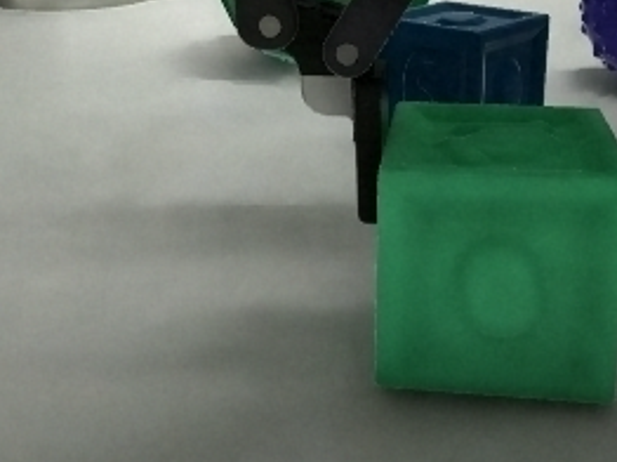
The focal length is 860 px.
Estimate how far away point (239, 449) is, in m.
0.18
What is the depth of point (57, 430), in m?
0.18
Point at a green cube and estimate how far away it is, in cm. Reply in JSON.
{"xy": [479, 232], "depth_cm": 18.5}
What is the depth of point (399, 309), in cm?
19.1
